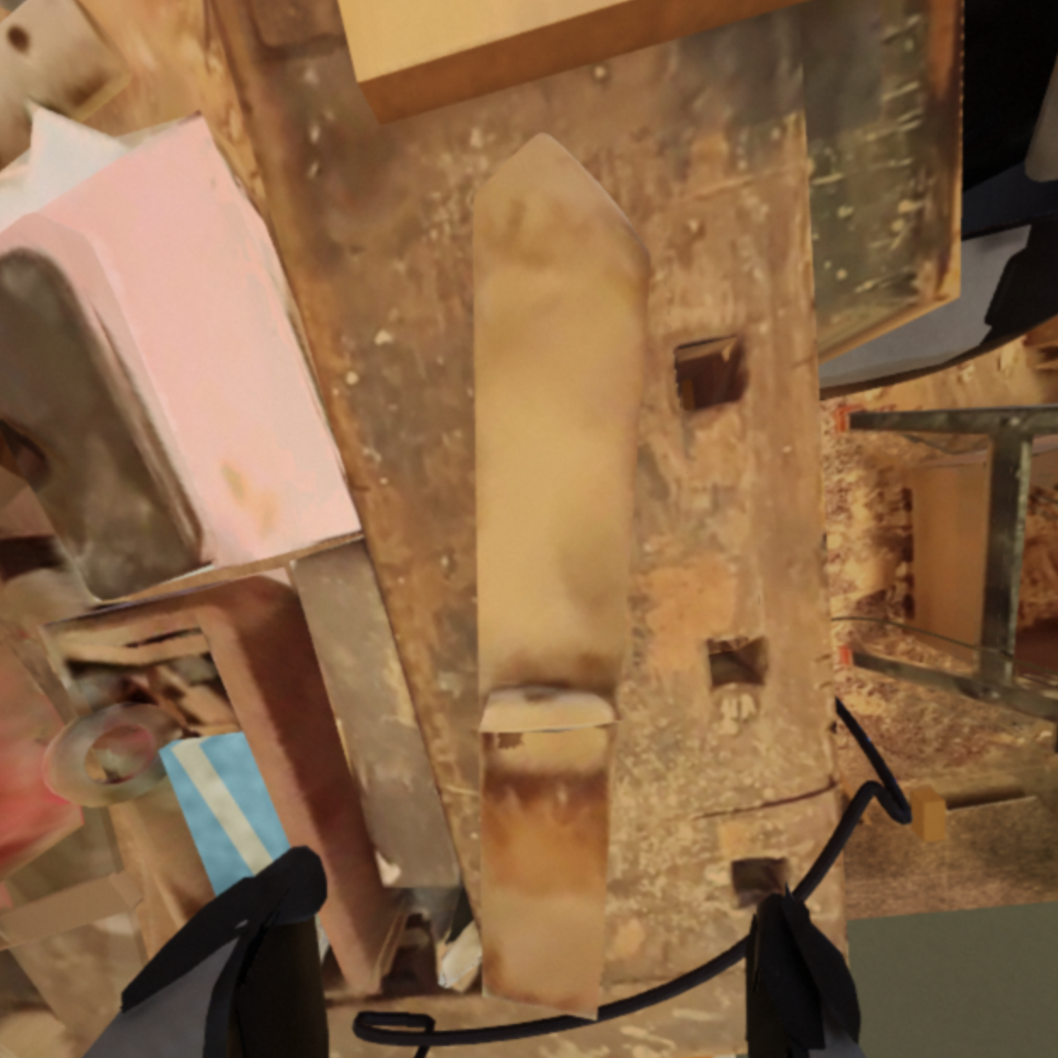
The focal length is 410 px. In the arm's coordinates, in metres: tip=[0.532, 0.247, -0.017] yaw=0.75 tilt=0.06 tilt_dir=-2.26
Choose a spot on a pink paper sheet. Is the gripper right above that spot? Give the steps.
Pink paper sheet: at (275, 481)
Spot straight below the gripper: (552, 750)
Gap right in the picture ≈ -0.156 m
Gap up in the picture ≈ 0.104 m
Picture right, in the arm's axes = (cos(yaw), sin(yaw)) = (cos(0.75), sin(0.75)) = (0.732, 0.682)
Picture up, in the arm's axes = (-sin(yaw), cos(yaw)) = (-0.682, 0.732)
Move = gap right · picture right + gap up · picture up = -0.156 · (0.732, 0.682) + 0.104 · (-0.682, 0.732) = (-0.185, -0.030) m
Goal = tip + move = (0.532, 0.247) + (-0.185, -0.030) = (0.347, 0.217) m
Distance to move = √((-0.185)² + (-0.030)²) = 0.187 m
Lined up (within 0.02 m)? 0.187 ≥ 0.02, so no
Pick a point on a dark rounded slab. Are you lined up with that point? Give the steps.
Dark rounded slab: at (79, 408)
Spot straight below the gripper: (552, 750)
Gap right in the picture ≈ -0.250 m
Gap up in the picture ≈ 0.141 m
Picture right, in the arm's axes = (cos(yaw), sin(yaw)) = (cos(0.75), sin(0.75)) = (0.732, 0.682)
Picture up, in the arm's axes = (-sin(yaw), cos(yaw)) = (-0.682, 0.732)
Move = gap right · picture right + gap up · picture up = -0.250 · (0.732, 0.682) + 0.141 · (-0.682, 0.732) = (-0.279, -0.067) m
Goal = tip + move = (0.532, 0.247) + (-0.279, -0.067) = (0.253, 0.180) m
Distance to move = √((-0.279)² + (-0.067)²) = 0.287 m
Lined up (within 0.02 m)? 0.287 ≥ 0.02, so no
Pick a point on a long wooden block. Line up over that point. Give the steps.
Long wooden block: at (583, 413)
Spot straight below the gripper: (552, 750)
Gap right in the picture ≈ 0.010 m
Gap up in the picture ≈ 0.126 m
Picture right, in the arm's axes = (cos(yaw), sin(yaw)) = (cos(0.75), sin(0.75)) = (0.732, 0.682)
Picture up, in the arm's axes = (-sin(yaw), cos(yaw)) = (-0.682, 0.732)
Move = gap right · picture right + gap up · picture up = 0.010 · (0.732, 0.682) + 0.126 · (-0.682, 0.732) = (-0.079, 0.099) m
Goal = tip + move = (0.532, 0.247) + (-0.079, 0.099) = (0.453, 0.346) m
Distance to move = √((-0.079)² + 0.099²) = 0.127 m
Lined up to begin with (within 0.02 m)? 0.127 ≥ 0.02, so no
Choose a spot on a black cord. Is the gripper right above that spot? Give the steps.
Black cord: at (607, 1014)
Spot straight below the gripper: (552, 750)
Gap right in the picture ≈ 0.030 m
Gap up in the picture ≈ -0.194 m
Picture right, in the arm's axes = (cos(yaw), sin(yaw)) = (cos(0.75), sin(0.75)) = (0.732, 0.682)
Picture up, in the arm's axes = (-sin(yaw), cos(yaw)) = (-0.682, 0.732)
Move = gap right · picture right + gap up · picture up = 0.030 · (0.732, 0.682) + (-0.194) · (-0.682, 0.732) = (0.154, -0.122) m
Goal = tip + move = (0.532, 0.247) + (0.154, -0.122) = (0.686, 0.125) m
Distance to move = √(0.154² + (-0.122)²) = 0.196 m
Lined up (within 0.02 m)? 0.196 ≥ 0.02, so no
